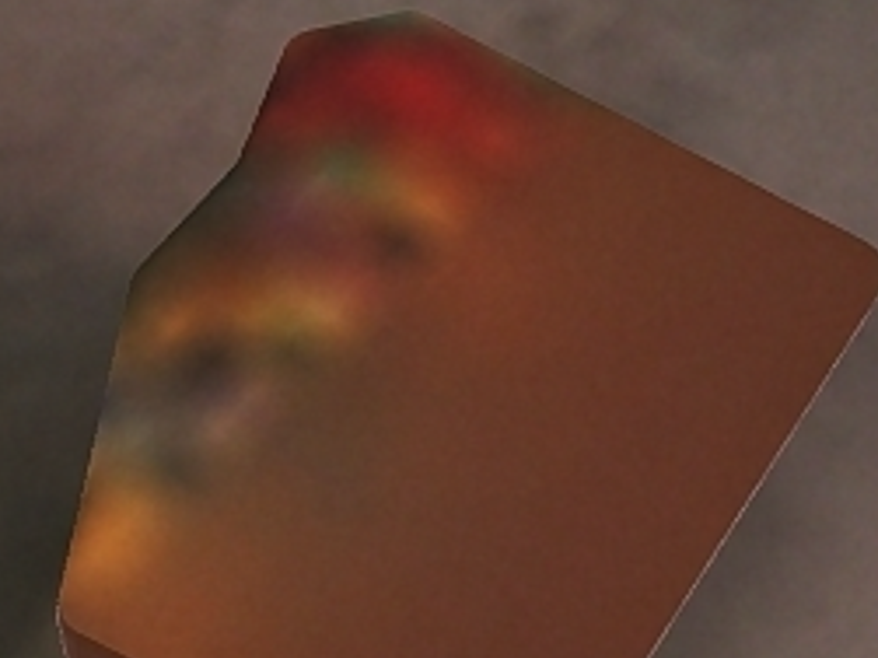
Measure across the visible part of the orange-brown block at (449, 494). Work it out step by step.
Real span ~ 13.8 cm
Opposite edges: (129, 290), (667, 632)
Span in the image = sqrt((667 - 129)**2 + (632 - 290)**2) = 638 px
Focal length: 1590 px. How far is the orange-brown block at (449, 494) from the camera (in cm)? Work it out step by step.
Distance from the camera = focal length * real span / span in the image = 1590 * 13.8 / 638 = 34.4 cm
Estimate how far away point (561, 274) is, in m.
0.36
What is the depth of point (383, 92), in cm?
37.8
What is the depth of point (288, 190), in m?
0.37
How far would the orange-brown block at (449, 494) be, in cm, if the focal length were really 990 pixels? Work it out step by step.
Distance from the camera = focal length * real span / span in the image = 990 * 13.8 / 638 = 21.4 cm
